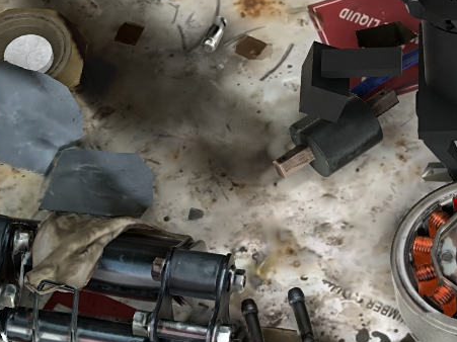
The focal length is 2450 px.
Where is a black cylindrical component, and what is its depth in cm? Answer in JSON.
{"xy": [345, 140], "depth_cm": 154.2}
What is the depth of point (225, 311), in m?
1.464
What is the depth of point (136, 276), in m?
1.498
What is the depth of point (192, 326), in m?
1.448
